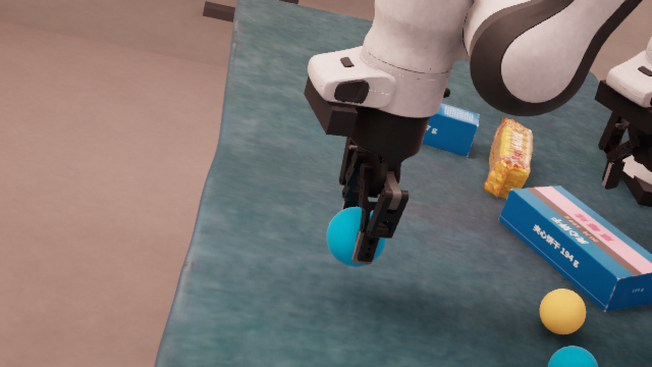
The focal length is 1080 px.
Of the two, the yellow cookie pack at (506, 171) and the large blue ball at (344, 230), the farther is the yellow cookie pack.
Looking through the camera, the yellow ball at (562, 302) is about 3.8 feet away.
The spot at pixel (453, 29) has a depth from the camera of 3.3 feet.
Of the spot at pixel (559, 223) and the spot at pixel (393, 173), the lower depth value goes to the spot at pixel (393, 173).
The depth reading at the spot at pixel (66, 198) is 8.6 feet.
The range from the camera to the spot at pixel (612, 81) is 4.1 feet.
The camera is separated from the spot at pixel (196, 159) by 9.7 feet.
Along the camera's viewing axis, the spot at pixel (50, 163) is 9.0 feet out.
